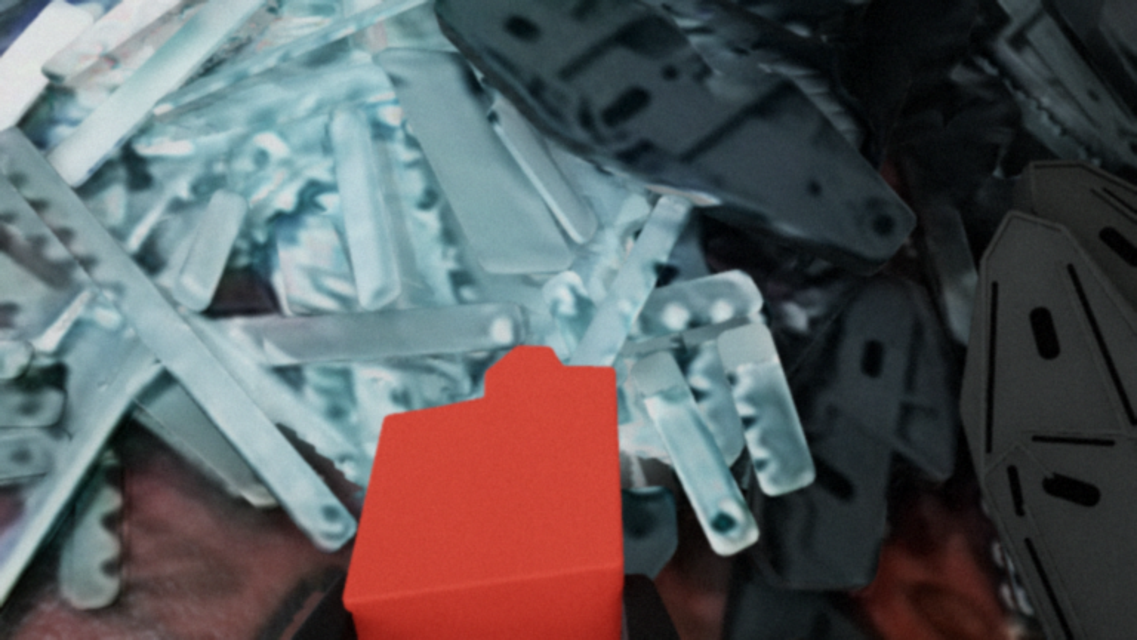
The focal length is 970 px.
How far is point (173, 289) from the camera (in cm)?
24.3
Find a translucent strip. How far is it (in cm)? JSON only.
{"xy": [366, 225], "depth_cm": 23.8}
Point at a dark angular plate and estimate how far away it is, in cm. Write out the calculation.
Location: (893, 347)
Endpoints: (762, 571), (942, 329)
Size in the image = sqrt((942 - 762)^2 + (571 - 329)^2) = 302 px
Real size: about 7.2 cm
Depth = focal length * real size / size in the image = 970 * 7.2 / 302 = 23.1 cm
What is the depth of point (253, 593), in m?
0.218
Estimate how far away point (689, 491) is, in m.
0.211
